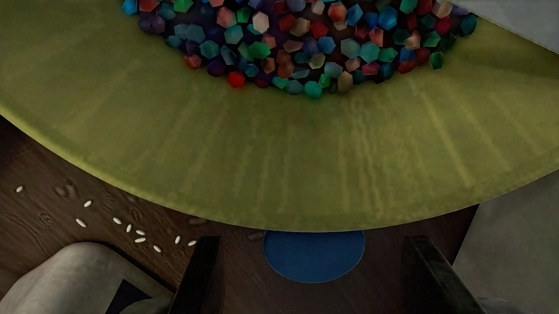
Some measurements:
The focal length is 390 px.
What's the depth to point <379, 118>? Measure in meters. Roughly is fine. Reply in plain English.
Point <379, 118> sits about 0.12 m away.
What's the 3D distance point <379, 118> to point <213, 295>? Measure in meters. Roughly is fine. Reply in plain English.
0.07 m or so.
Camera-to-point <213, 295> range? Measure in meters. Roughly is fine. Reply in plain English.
Point <213, 295> sits about 0.10 m away.
